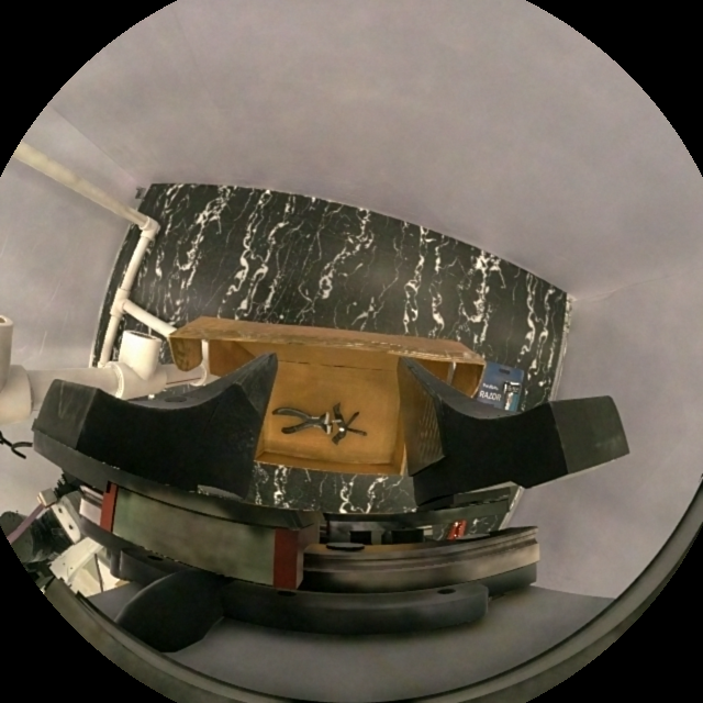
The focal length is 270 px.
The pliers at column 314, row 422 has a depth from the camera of 47 cm.
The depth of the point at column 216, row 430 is 8 cm.
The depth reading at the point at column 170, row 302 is 48 cm.
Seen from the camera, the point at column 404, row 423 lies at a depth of 13 cm.
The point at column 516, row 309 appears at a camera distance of 49 cm.
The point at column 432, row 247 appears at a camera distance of 49 cm.
